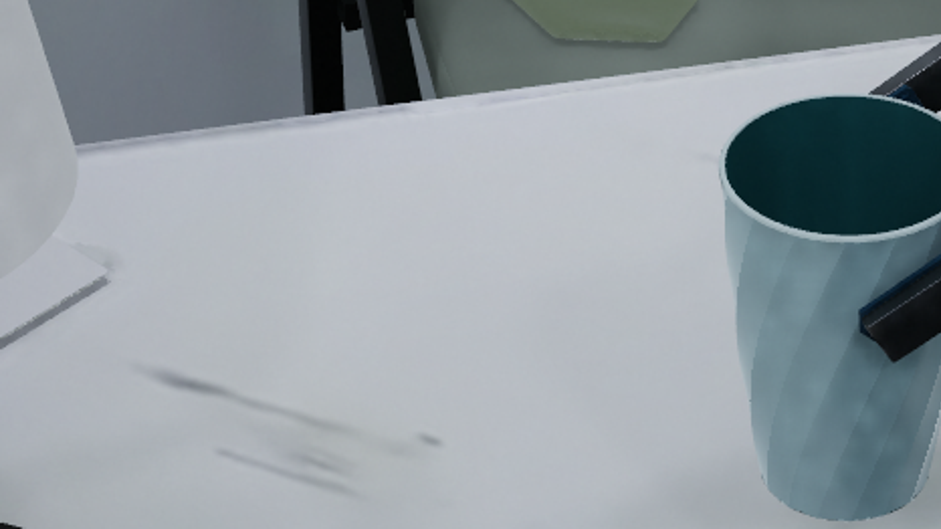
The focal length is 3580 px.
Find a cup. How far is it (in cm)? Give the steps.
Pixel: (897, 170)
Opposite edges: (848, 92), (848, 520)
Apparent span = 520 - 92 = 428 px
Real span: about 14.4 cm
Depth = focal length * real span / apparent span = 3580 * 14.4 / 428 = 120.4 cm
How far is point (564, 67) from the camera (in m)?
2.122
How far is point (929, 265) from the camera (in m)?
1.143
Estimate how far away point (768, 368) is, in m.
1.180
